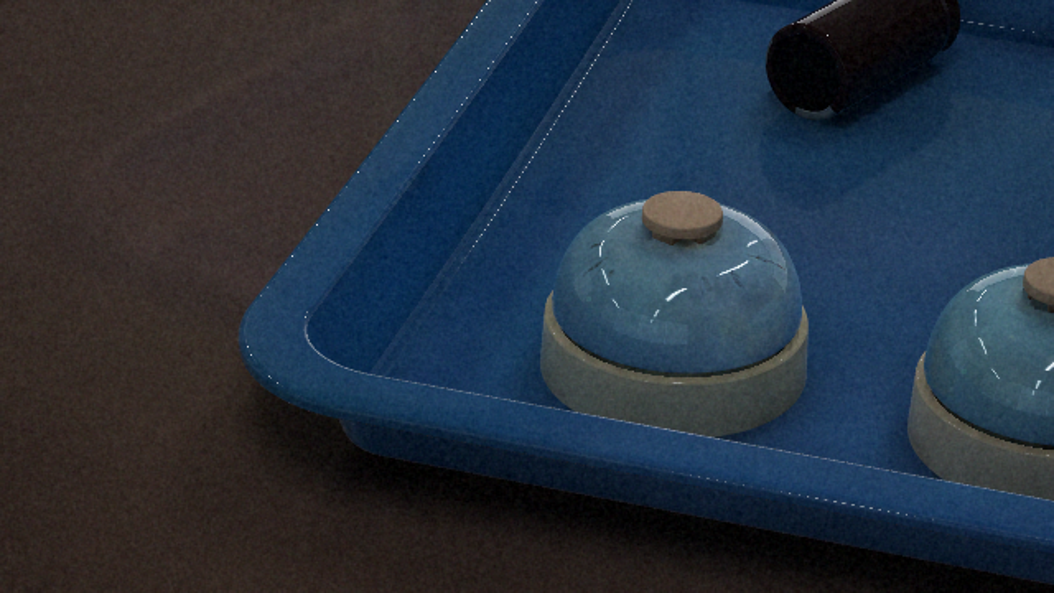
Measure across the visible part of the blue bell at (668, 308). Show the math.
Real size ≈ 6.4 cm
Endpoints: (553, 287), (808, 334)
Size in the image = √((808 − 553)² + (334 − 287)²) = 259 px
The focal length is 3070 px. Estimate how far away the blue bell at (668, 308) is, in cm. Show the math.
Distance from the camera = focal length × real size ÷ size in the image = 3070 × 6.4 ÷ 259 = 75.9 cm
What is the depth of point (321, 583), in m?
0.69
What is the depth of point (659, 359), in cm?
73.2
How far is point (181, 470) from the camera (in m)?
0.73
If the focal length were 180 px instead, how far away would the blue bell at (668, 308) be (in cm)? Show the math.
Distance from the camera = focal length × real size ÷ size in the image = 180 × 6.4 ÷ 259 = 4.4 cm
